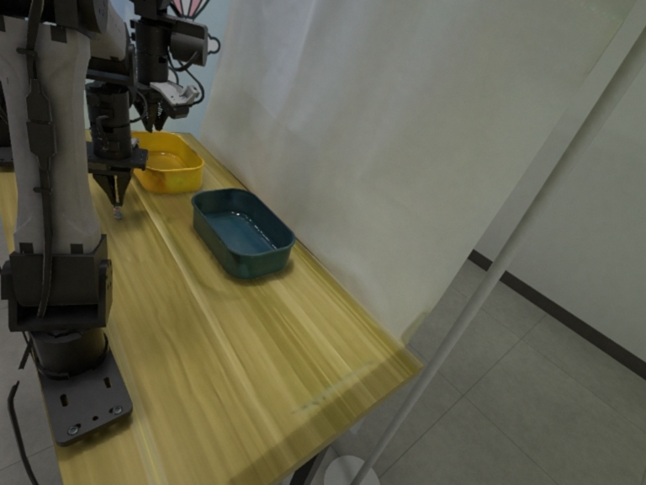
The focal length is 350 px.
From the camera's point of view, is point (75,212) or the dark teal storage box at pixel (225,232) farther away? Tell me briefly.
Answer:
The more distant is the dark teal storage box at pixel (225,232).
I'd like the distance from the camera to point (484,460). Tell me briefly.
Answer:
Roughly 124.1 cm.
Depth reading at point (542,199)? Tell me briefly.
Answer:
50.9 cm, roughly.
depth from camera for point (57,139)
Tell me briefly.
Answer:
Around 30.3 cm.
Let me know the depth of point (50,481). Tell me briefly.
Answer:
I'd say 90.9 cm.
